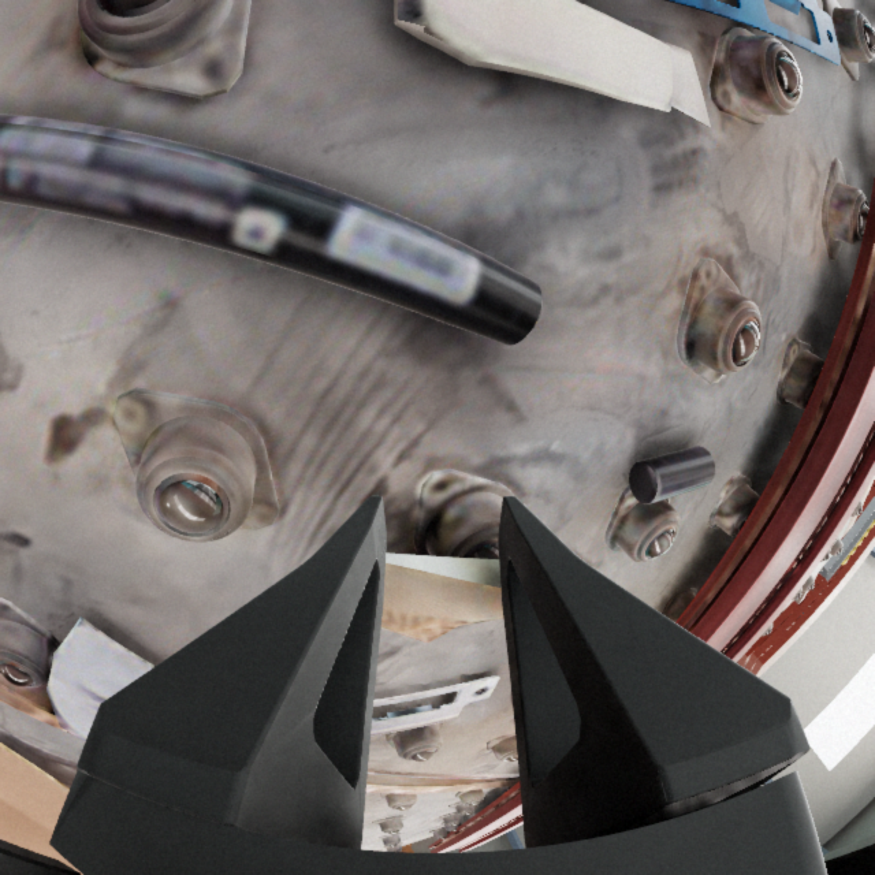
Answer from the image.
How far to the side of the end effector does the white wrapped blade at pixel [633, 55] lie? 4 cm to the right to line up with the white wrapped blade at pixel [633, 55].
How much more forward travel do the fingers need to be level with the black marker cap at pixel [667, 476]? 2 cm forward.
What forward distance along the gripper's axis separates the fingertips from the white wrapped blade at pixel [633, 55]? That'd be 2 cm.
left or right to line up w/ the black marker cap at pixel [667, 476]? right
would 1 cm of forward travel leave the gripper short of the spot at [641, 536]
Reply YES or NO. YES
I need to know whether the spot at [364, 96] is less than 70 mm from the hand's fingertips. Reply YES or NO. NO
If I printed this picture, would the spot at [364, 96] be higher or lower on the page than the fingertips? The spot at [364, 96] is higher in the picture.
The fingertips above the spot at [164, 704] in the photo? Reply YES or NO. YES.
